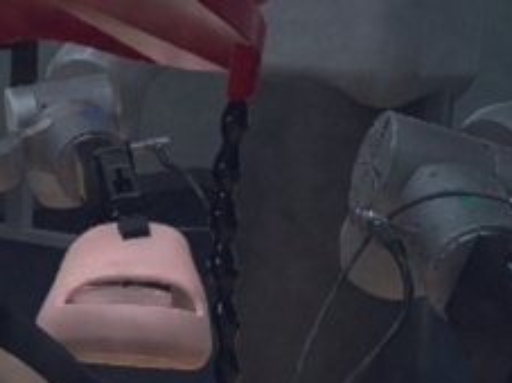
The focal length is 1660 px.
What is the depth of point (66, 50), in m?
1.337
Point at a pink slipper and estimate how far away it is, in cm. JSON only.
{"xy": [134, 325], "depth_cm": 95.8}
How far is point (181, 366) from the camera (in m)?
0.982
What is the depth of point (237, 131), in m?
0.818
